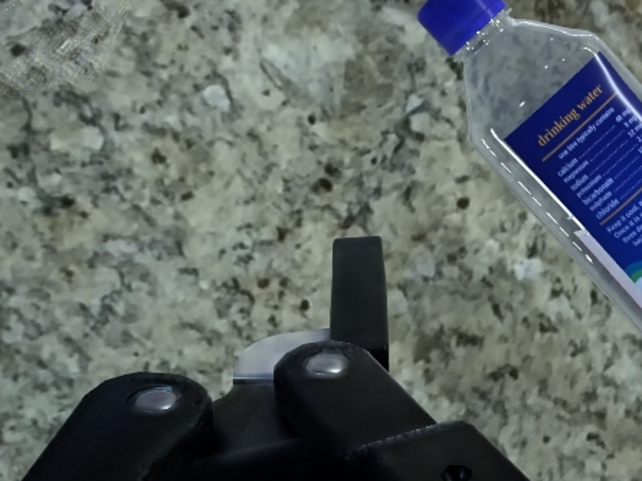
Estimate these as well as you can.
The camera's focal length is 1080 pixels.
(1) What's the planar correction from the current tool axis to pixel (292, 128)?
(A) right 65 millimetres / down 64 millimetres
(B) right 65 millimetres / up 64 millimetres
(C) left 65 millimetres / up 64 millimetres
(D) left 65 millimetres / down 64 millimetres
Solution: (D) left 65 millimetres / down 64 millimetres
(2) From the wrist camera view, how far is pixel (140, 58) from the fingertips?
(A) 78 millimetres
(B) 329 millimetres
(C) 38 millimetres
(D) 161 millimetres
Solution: (B) 329 millimetres
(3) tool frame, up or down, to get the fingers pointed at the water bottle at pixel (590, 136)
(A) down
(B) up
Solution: (A) down
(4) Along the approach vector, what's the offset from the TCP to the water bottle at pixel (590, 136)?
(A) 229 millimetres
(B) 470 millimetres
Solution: (A) 229 millimetres
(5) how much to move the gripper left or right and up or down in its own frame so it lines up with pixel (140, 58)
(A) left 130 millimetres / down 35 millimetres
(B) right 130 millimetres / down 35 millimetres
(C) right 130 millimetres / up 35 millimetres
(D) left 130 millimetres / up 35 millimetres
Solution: (A) left 130 millimetres / down 35 millimetres
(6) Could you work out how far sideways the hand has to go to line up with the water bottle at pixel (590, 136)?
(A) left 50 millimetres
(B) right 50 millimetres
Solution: (B) right 50 millimetres
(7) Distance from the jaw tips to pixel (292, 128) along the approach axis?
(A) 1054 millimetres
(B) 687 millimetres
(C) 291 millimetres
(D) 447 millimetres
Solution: (C) 291 millimetres
